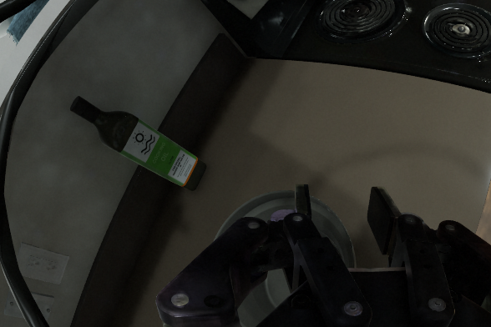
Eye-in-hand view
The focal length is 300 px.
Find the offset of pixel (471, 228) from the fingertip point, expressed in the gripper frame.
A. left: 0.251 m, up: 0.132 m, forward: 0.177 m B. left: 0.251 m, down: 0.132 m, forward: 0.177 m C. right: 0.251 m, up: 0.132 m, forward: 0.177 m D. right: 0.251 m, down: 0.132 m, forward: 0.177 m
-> D
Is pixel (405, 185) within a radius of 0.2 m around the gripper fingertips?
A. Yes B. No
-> B
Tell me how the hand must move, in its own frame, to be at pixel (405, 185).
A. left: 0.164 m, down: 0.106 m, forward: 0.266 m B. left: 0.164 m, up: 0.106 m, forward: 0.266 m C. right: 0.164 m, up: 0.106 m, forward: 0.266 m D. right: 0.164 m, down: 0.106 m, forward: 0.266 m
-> D
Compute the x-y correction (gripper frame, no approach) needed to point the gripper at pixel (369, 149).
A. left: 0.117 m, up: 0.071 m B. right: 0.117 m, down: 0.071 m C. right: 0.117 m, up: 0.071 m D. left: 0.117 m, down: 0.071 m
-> B
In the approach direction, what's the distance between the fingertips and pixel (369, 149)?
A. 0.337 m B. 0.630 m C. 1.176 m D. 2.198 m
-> A
